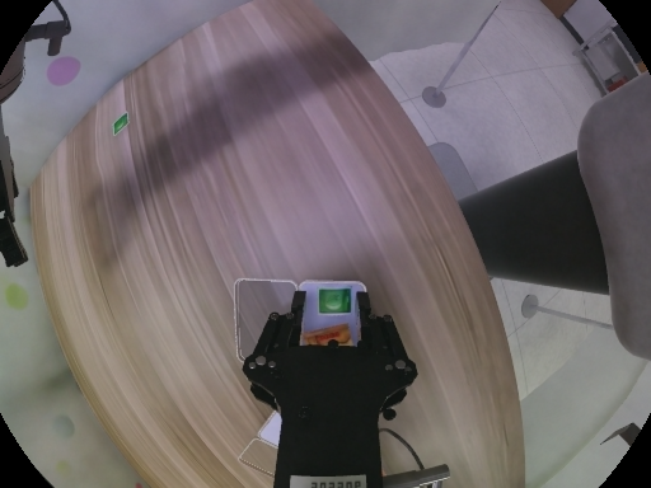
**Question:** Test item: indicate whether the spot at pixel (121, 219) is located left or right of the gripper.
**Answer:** Left, judging by the image.

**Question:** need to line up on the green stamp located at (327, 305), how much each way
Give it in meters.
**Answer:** Move 0.003m to the left and 0.022m down to align with the green stamp located at (327, 305).

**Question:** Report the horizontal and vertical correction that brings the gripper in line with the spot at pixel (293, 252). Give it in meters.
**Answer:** 0.034m to the left and 0.012m up should do it.

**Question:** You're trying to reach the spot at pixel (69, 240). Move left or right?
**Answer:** Left for the spot at pixel (69, 240).

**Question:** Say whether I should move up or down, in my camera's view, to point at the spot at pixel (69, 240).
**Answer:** Move up in the image.

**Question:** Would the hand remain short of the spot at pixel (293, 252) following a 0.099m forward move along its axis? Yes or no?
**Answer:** no

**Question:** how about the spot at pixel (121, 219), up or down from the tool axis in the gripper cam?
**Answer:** It has to go up to point at the spot at pixel (121, 219).

